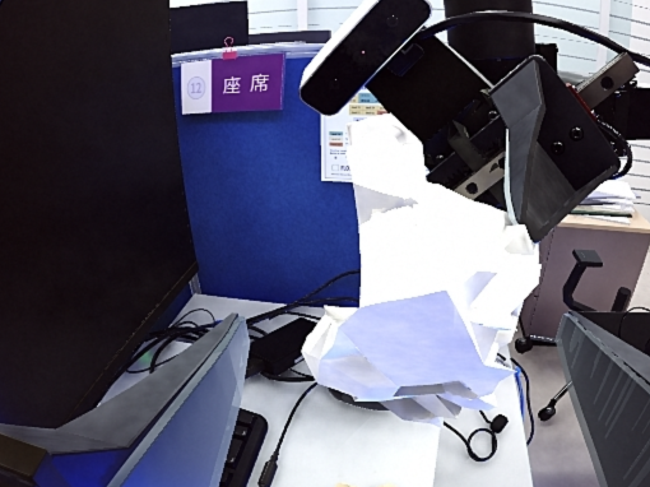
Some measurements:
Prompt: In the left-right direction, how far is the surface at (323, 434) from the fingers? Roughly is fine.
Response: Estimate: 6 cm left.

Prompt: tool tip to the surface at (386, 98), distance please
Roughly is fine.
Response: About 14 cm from the surface at (386, 98).

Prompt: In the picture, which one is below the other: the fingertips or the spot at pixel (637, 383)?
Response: In the picture, the spot at pixel (637, 383) is below the fingertips.

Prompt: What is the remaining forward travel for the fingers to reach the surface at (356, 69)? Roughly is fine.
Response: About 10 cm.

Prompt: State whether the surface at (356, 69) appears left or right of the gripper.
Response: Left, I think.

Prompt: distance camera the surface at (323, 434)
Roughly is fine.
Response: 45 cm.

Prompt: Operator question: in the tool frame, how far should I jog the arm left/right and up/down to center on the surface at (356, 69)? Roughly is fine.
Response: Move the gripper 2 cm left and 6 cm up.

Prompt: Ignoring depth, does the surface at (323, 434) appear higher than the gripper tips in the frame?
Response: No.

